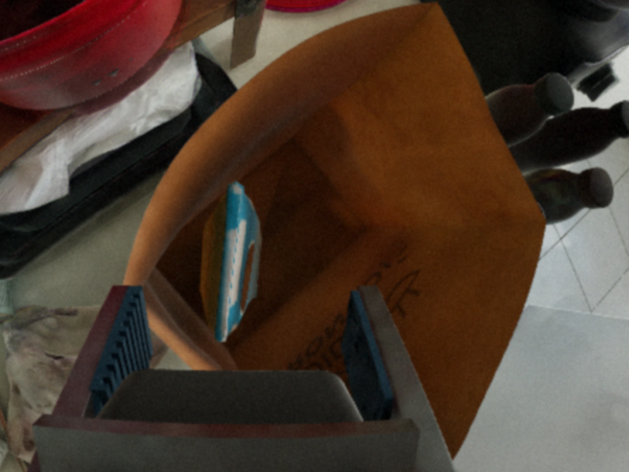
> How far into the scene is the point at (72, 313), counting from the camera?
33.3 cm
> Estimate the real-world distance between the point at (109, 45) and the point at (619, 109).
38.4 cm
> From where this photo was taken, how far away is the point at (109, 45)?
20.8 cm
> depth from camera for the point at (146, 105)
30.8 cm
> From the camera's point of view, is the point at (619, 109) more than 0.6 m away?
no
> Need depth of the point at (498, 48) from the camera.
42.9 cm
